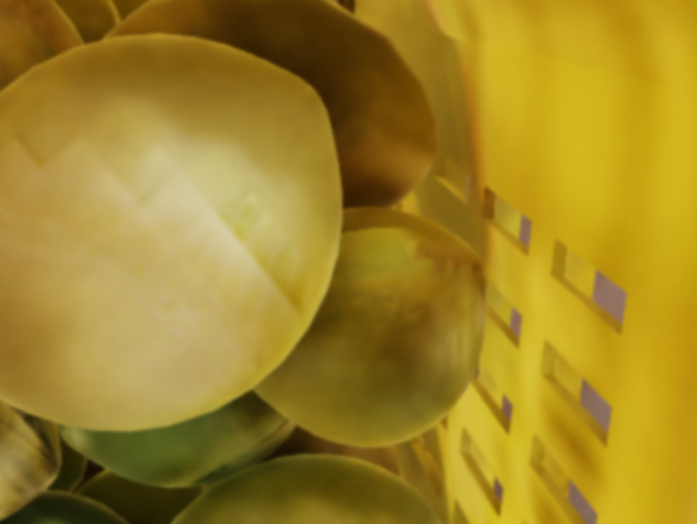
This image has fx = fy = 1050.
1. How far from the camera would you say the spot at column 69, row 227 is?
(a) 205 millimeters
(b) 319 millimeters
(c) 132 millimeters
c
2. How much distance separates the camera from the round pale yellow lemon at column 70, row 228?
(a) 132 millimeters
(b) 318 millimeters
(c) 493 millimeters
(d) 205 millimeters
a
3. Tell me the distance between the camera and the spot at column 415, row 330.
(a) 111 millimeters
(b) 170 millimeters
b
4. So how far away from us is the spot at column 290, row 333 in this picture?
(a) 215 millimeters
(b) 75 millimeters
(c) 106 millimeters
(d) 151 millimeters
d
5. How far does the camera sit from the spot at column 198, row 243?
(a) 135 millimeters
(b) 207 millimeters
a
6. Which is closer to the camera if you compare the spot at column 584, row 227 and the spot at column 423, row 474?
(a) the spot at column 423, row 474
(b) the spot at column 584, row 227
b
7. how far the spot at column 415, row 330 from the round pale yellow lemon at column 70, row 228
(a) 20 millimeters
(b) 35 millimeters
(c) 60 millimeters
c
